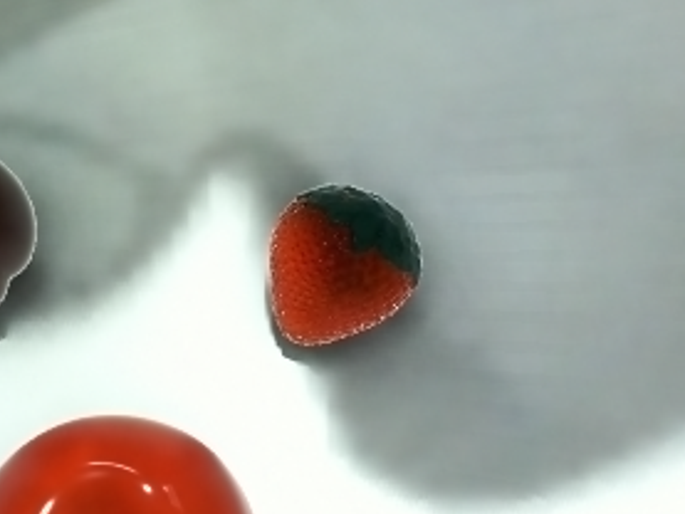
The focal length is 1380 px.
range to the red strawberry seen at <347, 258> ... 387 mm.
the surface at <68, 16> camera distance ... 454 mm.
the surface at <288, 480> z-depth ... 403 mm.
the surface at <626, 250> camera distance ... 433 mm.
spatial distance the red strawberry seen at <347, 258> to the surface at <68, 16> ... 137 mm.
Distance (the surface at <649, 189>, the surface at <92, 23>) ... 187 mm.
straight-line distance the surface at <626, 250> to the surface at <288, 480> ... 129 mm.
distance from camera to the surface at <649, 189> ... 440 mm.
